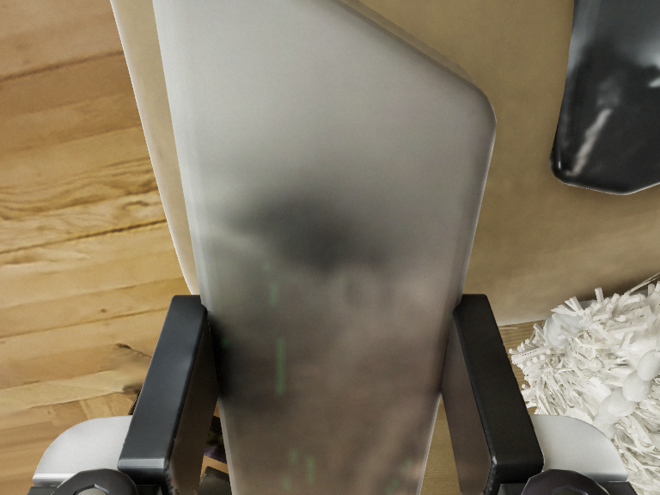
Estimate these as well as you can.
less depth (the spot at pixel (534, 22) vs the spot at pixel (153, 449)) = spot at pixel (153, 449)
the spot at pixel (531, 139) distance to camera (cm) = 16.5
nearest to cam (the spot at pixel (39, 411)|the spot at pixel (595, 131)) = spot at pixel (595, 131)
